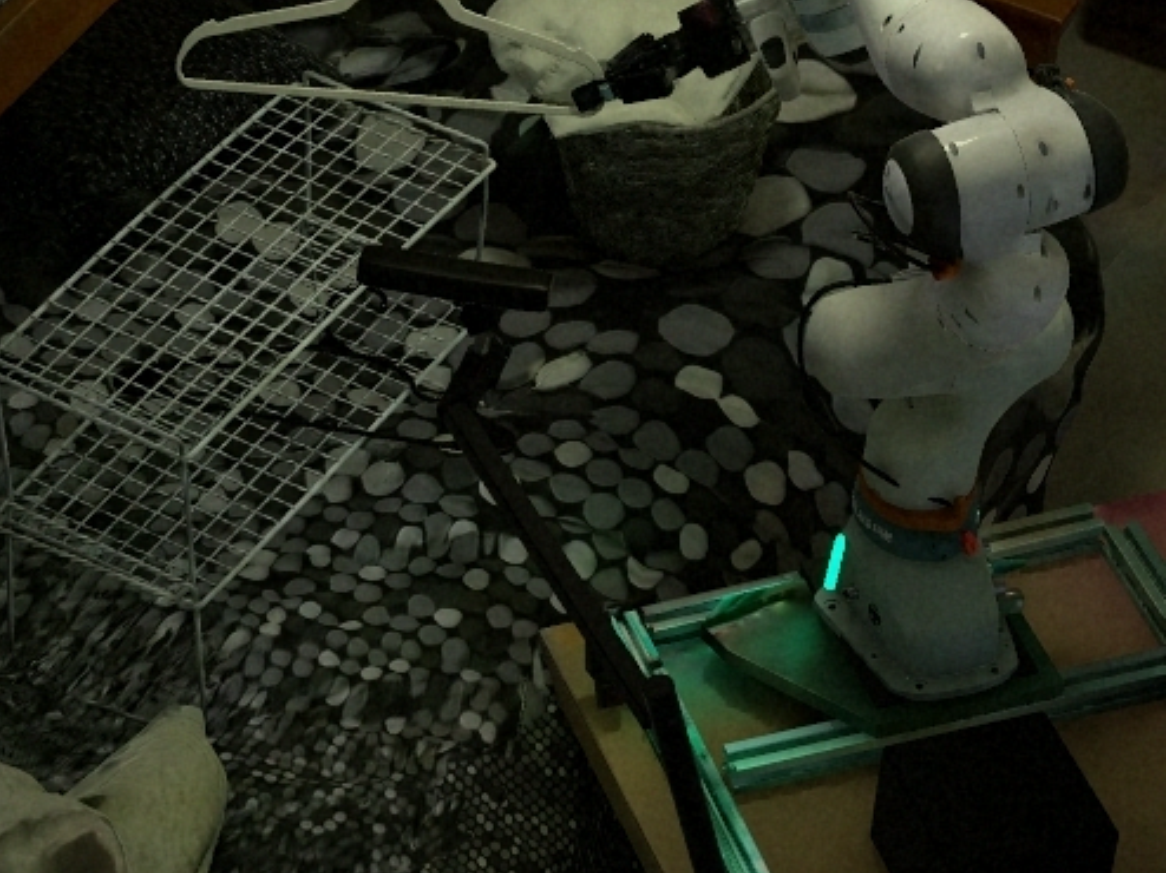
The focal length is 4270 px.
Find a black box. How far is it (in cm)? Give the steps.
Location: (994, 860)
Edge pixels: (873, 817), (1108, 817)
Size in pixels = 1108 − 873 = 235 px
Real size ≈ 23.2 cm
Depth = focal length × real size ÷ size in pixels = 4270 × 23.2 ÷ 235 = 421.5 cm
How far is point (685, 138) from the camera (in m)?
4.520
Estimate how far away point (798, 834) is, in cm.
409.8
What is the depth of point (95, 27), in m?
4.782
